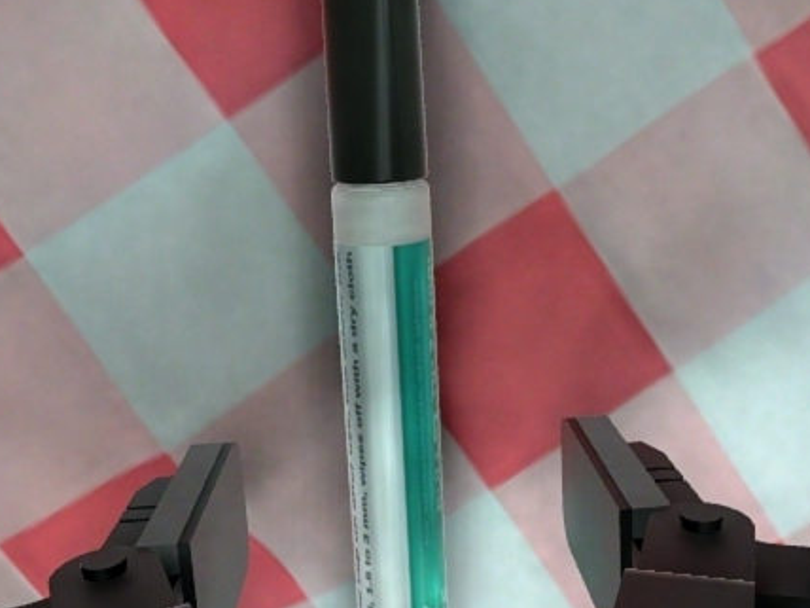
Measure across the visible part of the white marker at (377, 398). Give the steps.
Real size ≈ 1.6 cm
Endpoints: (344, 400), (438, 395)
Size in the image = √((438 - 344)² + (400 - 395)²) = 94 px
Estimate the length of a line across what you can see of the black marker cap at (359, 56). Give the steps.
Real size ≈ 1.5 cm
Endpoints: (324, 58), (421, 53)
Size in the image = √((421 - 324)² + (58 - 53)²) = 97 px
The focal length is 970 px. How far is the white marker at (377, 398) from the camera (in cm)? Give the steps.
Depth = focal length · real size / size in the image = 970 · 1.6 / 94 = 16.5 cm
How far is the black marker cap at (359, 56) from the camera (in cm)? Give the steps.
Depth = focal length · real size / size in the image = 970 · 1.5 / 97 = 15.0 cm
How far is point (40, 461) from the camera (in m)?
0.170
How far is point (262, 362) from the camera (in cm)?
16.9
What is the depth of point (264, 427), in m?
0.170
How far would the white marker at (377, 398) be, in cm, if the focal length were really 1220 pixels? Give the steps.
Depth = focal length · real size / size in the image = 1220 · 1.6 / 94 = 20.8 cm
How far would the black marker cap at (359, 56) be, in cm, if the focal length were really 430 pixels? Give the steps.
Depth = focal length · real size / size in the image = 430 · 1.5 / 97 = 6.6 cm
